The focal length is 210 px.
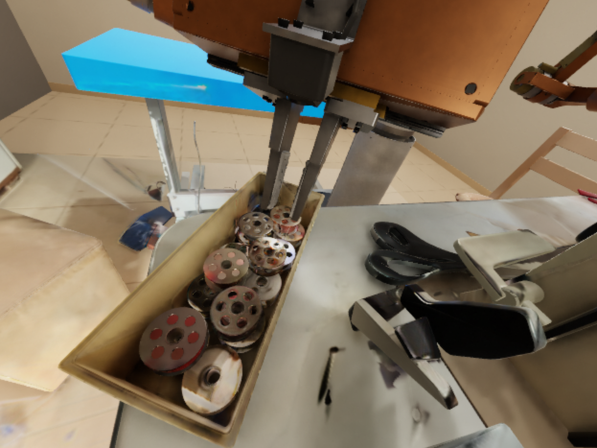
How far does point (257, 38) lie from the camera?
99 millimetres

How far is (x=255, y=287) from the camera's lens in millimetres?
130

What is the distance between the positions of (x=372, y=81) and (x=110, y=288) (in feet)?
2.943

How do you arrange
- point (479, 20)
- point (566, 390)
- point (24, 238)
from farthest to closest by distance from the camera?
point (24, 238) > point (566, 390) > point (479, 20)

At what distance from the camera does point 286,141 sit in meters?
0.128

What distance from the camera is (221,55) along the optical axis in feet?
0.411

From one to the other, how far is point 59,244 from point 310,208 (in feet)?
2.305

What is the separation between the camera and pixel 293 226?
167 mm

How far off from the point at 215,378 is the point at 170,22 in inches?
16.39

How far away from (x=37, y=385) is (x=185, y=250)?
33.78 inches

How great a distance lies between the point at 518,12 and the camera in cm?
7.9

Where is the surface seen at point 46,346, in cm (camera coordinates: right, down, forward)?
(-64.3, 31.4, 52.4)

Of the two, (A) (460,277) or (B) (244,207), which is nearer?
(B) (244,207)

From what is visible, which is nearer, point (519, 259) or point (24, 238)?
point (519, 259)

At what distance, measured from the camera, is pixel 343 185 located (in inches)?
26.29

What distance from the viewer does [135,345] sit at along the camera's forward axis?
0.311ft

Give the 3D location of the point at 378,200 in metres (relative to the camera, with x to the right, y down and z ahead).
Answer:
(0.263, -0.077, 0.673)
